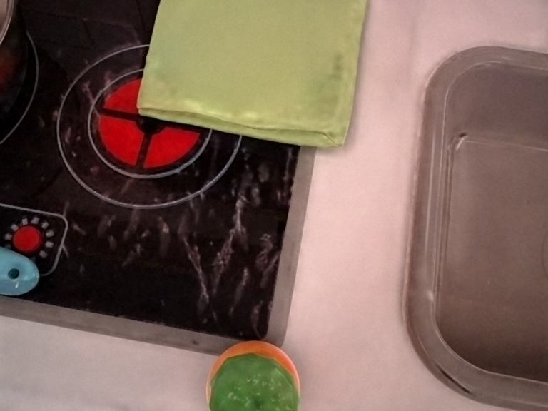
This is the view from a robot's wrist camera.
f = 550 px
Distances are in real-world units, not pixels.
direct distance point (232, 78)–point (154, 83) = 0.039 m
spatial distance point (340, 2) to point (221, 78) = 0.080 m
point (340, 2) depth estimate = 0.295 m
